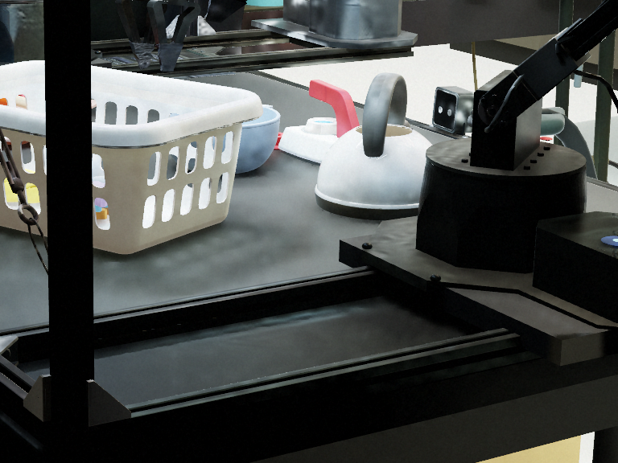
[request] Which is more close to camera, pixel (430, 287) or pixel (219, 64)?
[reply] Pixel (430, 287)
[request] How distant is pixel (430, 287) from the white basket @ (129, 189)?
[reply] 27 cm
[request] I'm trying to figure out if pixel (114, 33) or the white basket @ (129, 189) is closer to the camera. Which?
[reply] The white basket @ (129, 189)
[request] In this picture, how far from the camera is pixel (599, 276)?
[reply] 115 cm
[request] Now determine: pixel (223, 36) or pixel (349, 214), which is farther from the camera?
[reply] Pixel (223, 36)
[request] Camera-to-pixel (88, 8) range?
[reply] 92 cm
[request] Distance between pixel (223, 36) and pixel (599, 276) please
[reply] 128 cm
